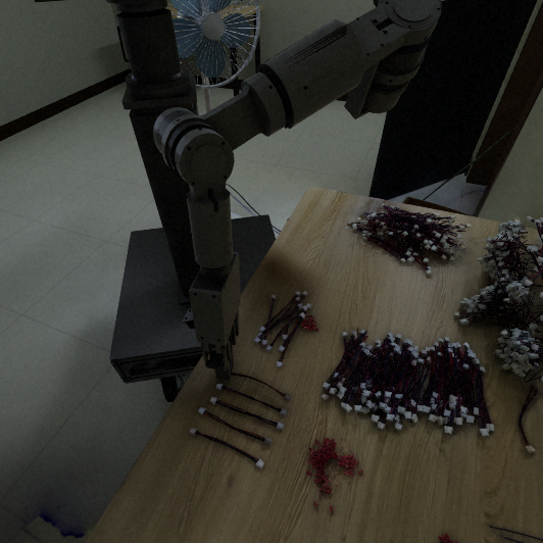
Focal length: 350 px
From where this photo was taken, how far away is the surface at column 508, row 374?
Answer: 58.0 centimeters
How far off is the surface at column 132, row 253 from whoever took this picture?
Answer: 129.1 centimeters
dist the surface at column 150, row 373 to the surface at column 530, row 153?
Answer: 148.5 centimeters
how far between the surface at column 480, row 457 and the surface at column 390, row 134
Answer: 177.9 centimeters
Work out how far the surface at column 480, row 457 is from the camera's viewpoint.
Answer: 48.8 centimeters
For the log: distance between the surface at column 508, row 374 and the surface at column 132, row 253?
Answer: 118.6 centimeters
